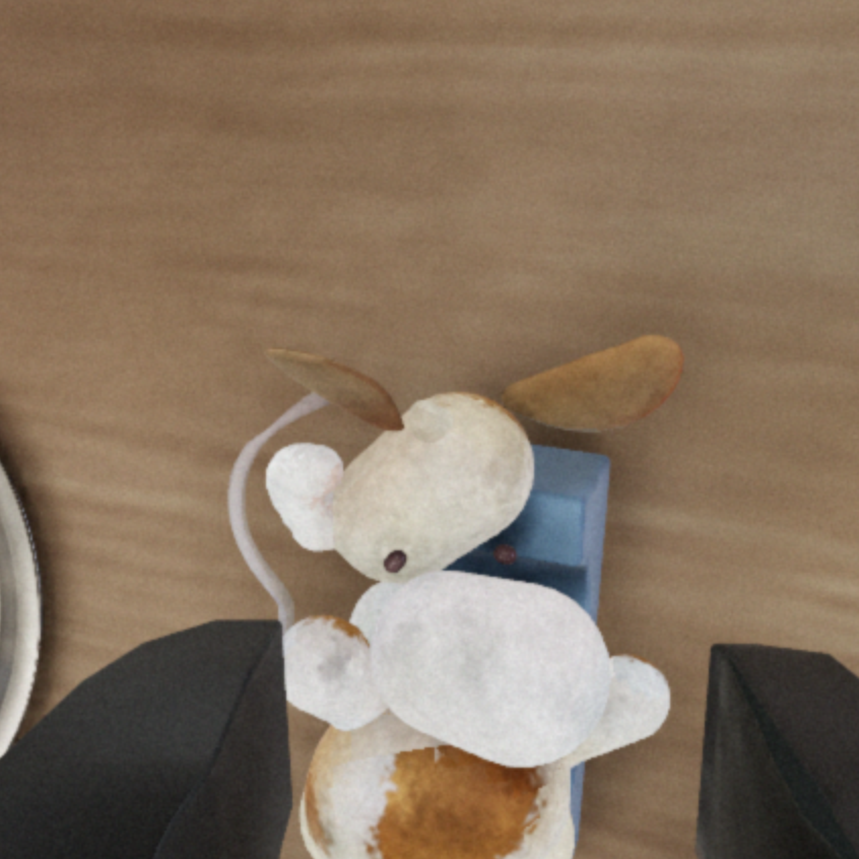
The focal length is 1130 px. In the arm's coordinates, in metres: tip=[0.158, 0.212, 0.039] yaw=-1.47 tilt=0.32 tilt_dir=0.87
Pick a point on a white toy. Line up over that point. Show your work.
White toy: pixel (405, 805)
Spot straight below the gripper: (512, 688)
Error right in the picture ≈ -0.015 m
Error up in the picture ≈ -0.018 m
Picture right, in the arm's axes = (cos(yaw), sin(yaw)) = (cos(-1.47), sin(-1.47)) = (0.101, -0.995)
Picture up, in the arm's axes = (-sin(yaw), cos(yaw)) = (0.995, 0.101)
Move = error right × picture right + error up × picture up = -0.015 × (0.101, -0.995) + (-0.018) × (0.995, 0.101) = (-0.019, 0.013) m
New position = tip + move = (0.158, 0.212) + (-0.019, 0.013) = (0.139, 0.225) m
Length of the move = √((-0.019)² + 0.013²) = 0.023 m
Lined up already (within 0.02 m)? 0.023 ≥ 0.02, so no
